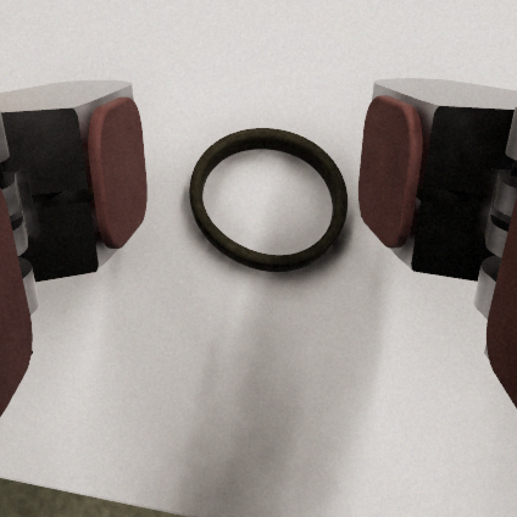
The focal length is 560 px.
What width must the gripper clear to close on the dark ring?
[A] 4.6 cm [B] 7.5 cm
[A] 4.6 cm
